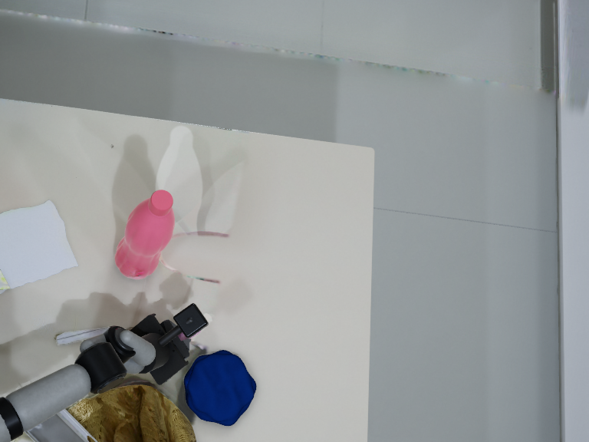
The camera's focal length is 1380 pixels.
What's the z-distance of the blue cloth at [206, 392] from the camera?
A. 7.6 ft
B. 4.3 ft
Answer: A. 7.6 ft
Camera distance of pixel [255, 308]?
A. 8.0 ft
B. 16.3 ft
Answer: A. 8.0 ft
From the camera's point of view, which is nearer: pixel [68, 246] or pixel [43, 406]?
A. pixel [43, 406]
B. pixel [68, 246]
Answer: A. pixel [43, 406]
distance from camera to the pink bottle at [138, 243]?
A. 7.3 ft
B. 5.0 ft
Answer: A. 7.3 ft
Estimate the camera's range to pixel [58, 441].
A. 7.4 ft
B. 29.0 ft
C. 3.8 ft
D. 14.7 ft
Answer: A. 7.4 ft
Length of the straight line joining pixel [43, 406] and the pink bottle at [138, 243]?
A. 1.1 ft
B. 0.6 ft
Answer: A. 1.1 ft
